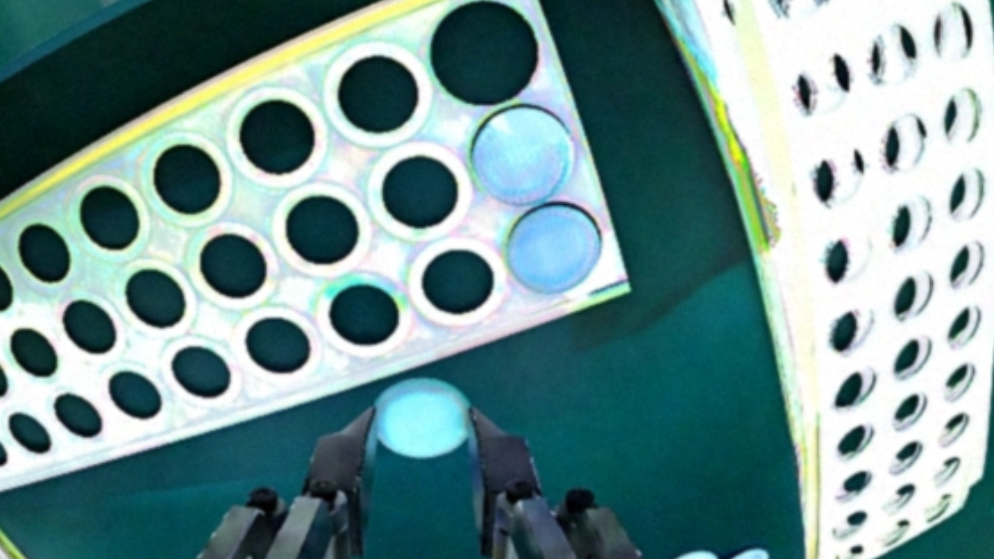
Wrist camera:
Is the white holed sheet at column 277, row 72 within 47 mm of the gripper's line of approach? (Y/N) N.
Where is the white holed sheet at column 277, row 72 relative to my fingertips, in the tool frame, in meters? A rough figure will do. left 0.04, up 0.11, forward 0.01
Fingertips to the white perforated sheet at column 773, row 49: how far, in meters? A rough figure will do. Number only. 0.16
